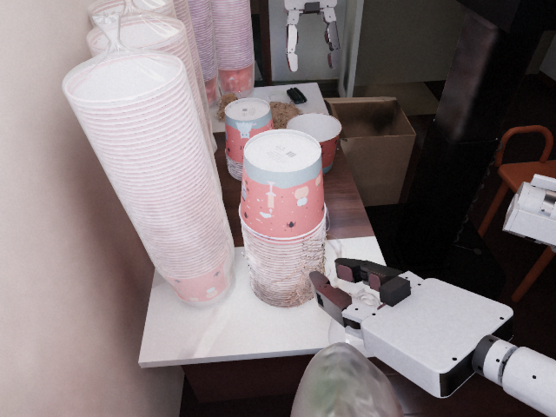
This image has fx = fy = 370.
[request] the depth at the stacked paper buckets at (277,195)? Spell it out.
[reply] Five hundred ninety-five millimetres
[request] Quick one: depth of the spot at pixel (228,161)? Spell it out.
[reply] One thousand one hundred thirty millimetres
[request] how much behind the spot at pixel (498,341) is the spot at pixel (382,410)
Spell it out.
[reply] Two hundred thirty-five millimetres
